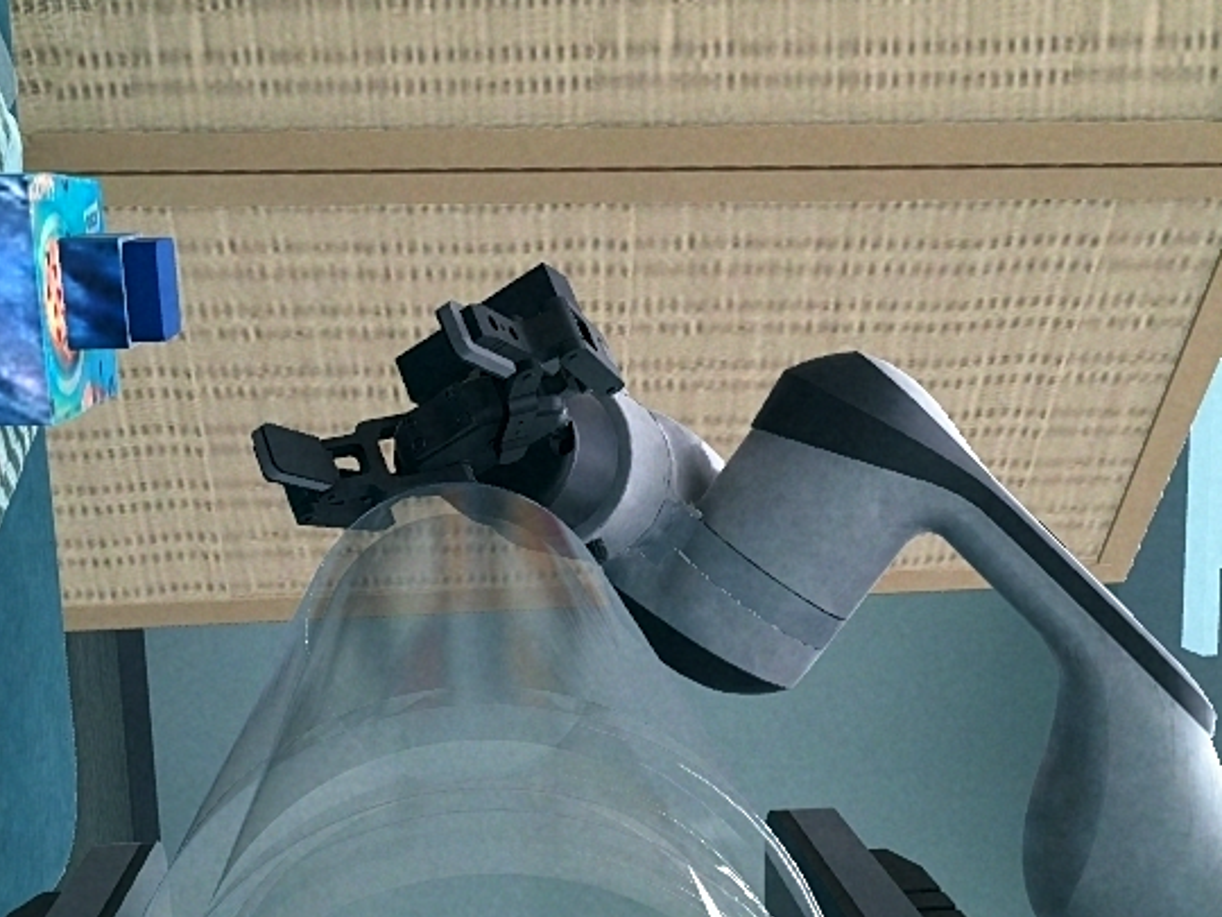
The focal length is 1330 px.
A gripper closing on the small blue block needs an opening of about 0.07 metres.
